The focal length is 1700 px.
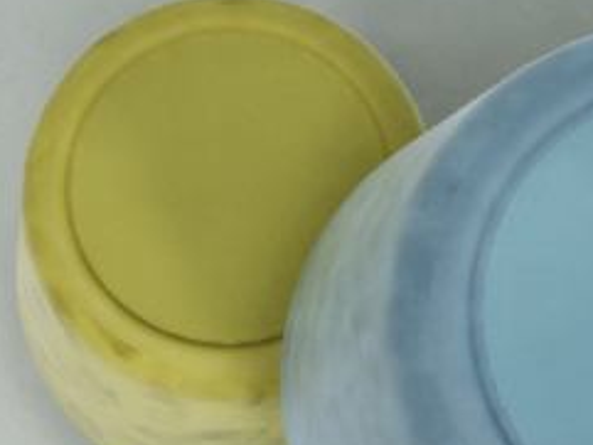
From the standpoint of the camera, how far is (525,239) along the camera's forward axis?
146mm

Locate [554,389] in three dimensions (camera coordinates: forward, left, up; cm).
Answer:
(14.4, -2.2, -1.4)

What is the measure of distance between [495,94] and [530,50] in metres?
0.175

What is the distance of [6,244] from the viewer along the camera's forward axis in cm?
31.5

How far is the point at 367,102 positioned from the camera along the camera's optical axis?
0.234 meters

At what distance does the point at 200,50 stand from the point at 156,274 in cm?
3.2

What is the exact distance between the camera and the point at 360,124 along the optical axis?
23.4 cm

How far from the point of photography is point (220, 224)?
0.231 meters

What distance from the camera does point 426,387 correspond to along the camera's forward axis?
0.476 ft

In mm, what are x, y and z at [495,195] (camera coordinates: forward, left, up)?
(146, -17, 2)

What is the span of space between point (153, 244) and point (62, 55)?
0.329ft

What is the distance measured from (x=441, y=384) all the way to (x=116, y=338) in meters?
0.092

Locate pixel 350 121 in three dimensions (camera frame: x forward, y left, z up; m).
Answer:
(0.234, -0.007, 0.014)

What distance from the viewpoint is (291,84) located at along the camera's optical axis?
235mm

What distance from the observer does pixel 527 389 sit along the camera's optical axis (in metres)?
0.144

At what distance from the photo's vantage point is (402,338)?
0.484 ft
